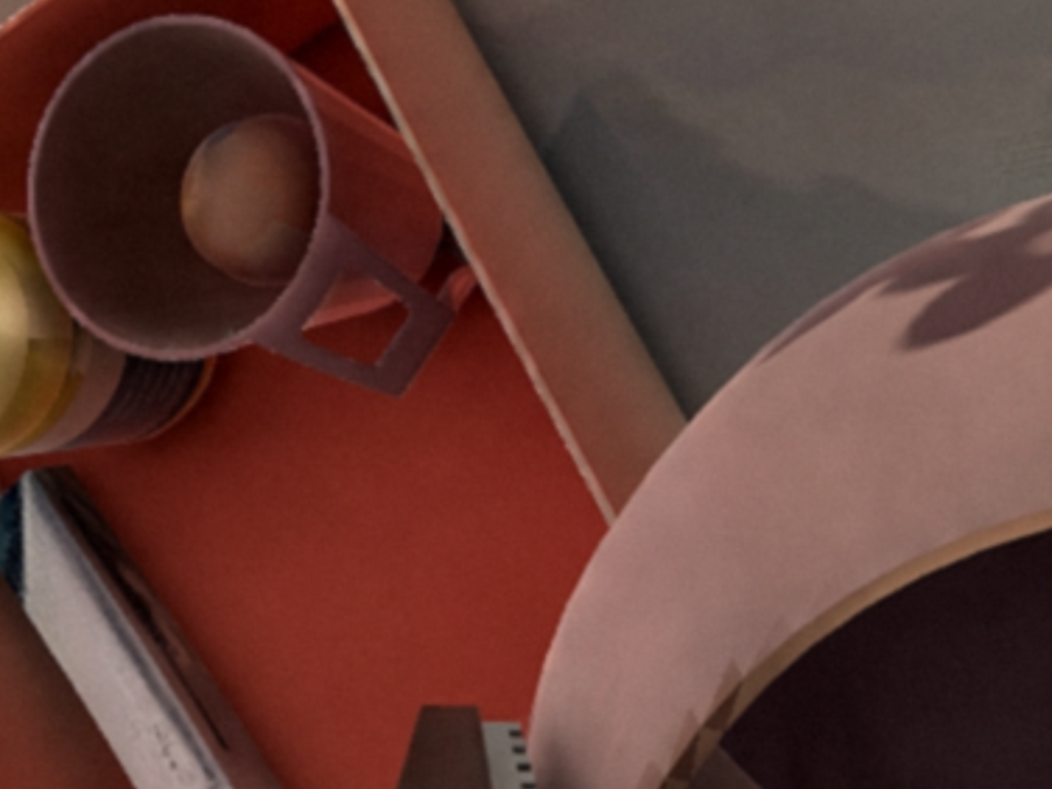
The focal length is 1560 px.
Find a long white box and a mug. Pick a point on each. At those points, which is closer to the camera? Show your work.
Long white box: pixel (65, 544), depth ≈ 44.4 cm
Mug: pixel (135, 236), depth ≈ 38.4 cm
Depths: 38.4 < 44.4
Closer: mug
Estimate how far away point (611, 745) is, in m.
0.108
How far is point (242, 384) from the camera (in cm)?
44.7
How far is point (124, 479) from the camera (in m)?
0.461
